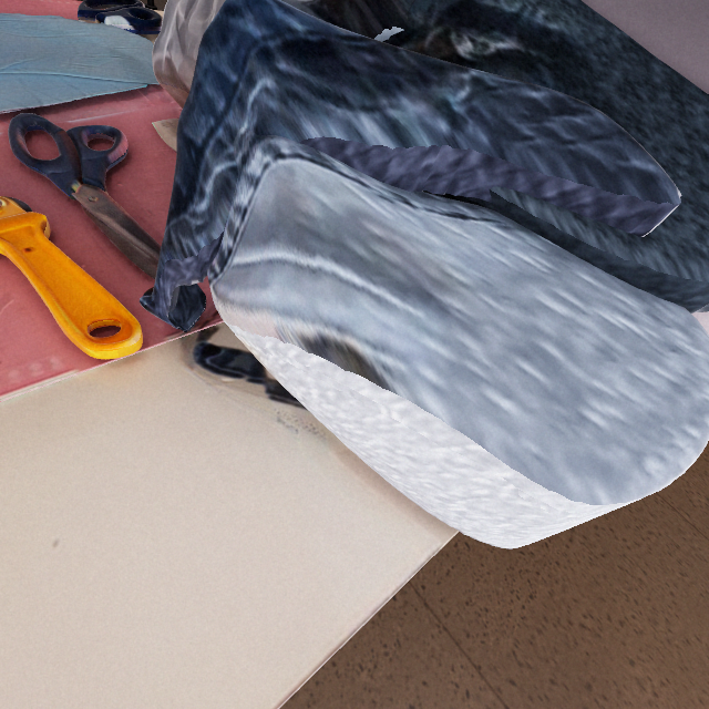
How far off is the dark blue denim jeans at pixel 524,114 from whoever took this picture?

6.1 inches.

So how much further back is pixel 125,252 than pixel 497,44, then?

3.9 inches.

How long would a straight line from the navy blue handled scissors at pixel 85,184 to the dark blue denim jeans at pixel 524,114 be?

12.6 inches.

